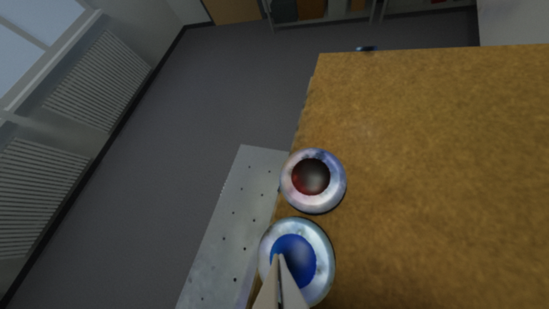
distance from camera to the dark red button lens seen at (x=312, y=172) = 0.163 m
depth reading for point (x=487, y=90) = 0.180 m
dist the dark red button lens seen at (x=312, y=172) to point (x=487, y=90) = 0.214 m
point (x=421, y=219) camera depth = 0.156 m
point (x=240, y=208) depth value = 0.654 m
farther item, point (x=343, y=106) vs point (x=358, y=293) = Point (x=343, y=106)
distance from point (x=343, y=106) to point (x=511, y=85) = 0.165 m
